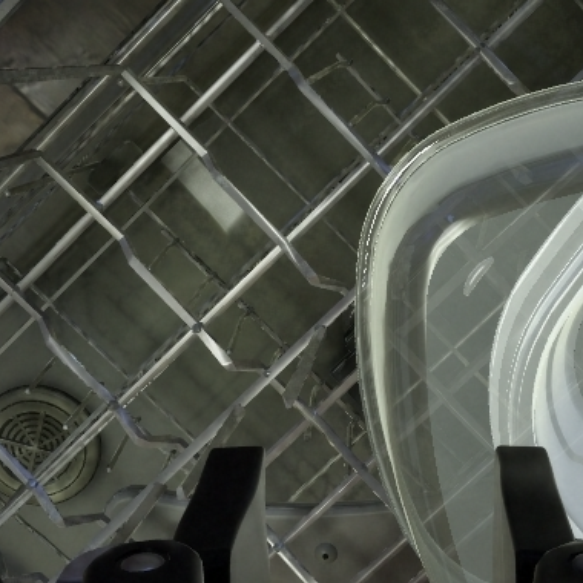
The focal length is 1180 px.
Figure out whether the spot at 48,134 lies left or right of the hand.
Answer: left
Find the depth of the spot at 26,299. Measure in centimetres.
Answer: 40.2
Sideways distance, fingertips to the spot at 98,539? Measure in centimetres. Count right as positive.
Answer: -10.5
quick check: the spot at 26,299 left or right of the tool tip
Answer: left
